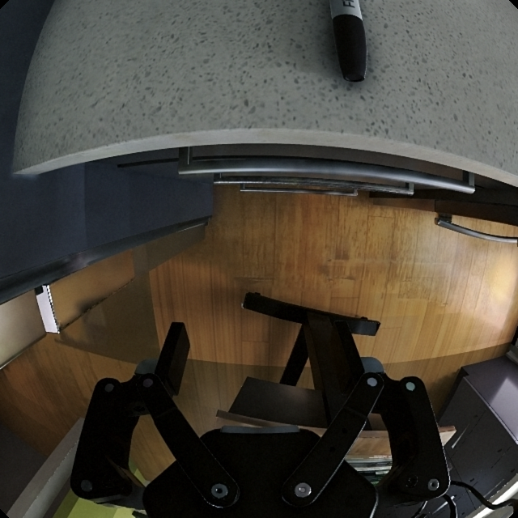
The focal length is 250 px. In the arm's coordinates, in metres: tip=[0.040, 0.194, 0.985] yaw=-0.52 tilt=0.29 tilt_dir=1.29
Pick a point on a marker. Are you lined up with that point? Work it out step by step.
Marker: at (346, 17)
Where the gripper would land: (274, 217)
Gap right in the image ≈ 0.057 m
Gap up in the image ≈ 0.202 m
Image right, in the arm's axes = (cos(yaw), sin(yaw)) = (cos(-0.52), sin(-0.52)) = (0.868, -0.497)
Image up, in the arm's axes = (-sin(yaw), cos(yaw)) = (0.497, 0.868)
Move = gap right × image right + gap up × image up = 0.057 × (0.868, -0.497) + 0.202 × (0.497, 0.868) = (0.150, 0.147) m
Target = tip + move = (0.040, 0.194) + (0.150, 0.147) = (0.190, 0.341) m
Distance to move = √(0.150² + 0.147²) = 0.210 m
Lined up (within 0.02 m)? 0.210 ≥ 0.02, so no
